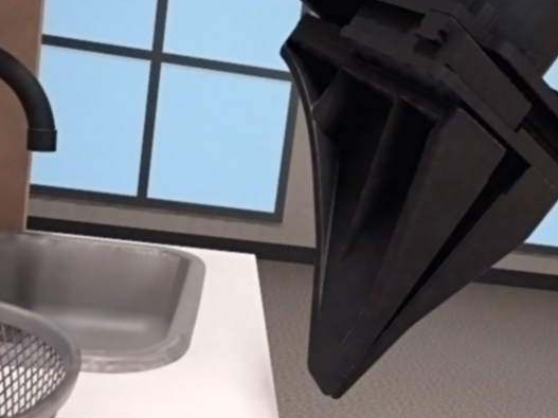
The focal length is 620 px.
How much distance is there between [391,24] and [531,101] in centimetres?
4.1

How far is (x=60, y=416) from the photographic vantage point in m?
0.250

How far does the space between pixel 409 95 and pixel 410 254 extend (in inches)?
1.56

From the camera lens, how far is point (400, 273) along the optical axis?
5.96 inches

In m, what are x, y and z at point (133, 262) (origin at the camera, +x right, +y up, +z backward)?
(-0.120, -0.045, -0.519)

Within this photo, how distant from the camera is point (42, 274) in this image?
514 mm

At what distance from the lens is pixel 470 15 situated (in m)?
0.136

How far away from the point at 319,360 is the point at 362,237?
3.5 centimetres

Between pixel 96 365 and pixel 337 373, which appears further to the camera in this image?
pixel 96 365

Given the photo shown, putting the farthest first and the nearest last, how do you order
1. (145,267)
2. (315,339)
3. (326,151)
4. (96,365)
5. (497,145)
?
1. (145,267)
2. (96,365)
3. (326,151)
4. (315,339)
5. (497,145)

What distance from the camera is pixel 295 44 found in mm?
219

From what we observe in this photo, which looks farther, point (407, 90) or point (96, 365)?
point (96, 365)

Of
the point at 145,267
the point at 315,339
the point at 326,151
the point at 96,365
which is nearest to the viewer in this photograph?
the point at 315,339

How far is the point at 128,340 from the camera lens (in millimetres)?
503

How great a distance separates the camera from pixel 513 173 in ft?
0.510

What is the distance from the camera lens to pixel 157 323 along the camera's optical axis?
1.703ft

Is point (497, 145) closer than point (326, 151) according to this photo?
Yes

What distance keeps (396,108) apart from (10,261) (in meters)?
0.433

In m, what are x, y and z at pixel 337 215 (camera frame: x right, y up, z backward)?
(0.018, -0.002, -0.183)

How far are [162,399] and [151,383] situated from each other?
0.053 ft

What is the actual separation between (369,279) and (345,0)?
9.9 cm

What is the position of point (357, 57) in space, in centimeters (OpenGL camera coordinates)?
(2.3, 4.5, -18.0)

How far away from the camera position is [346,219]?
17.9cm
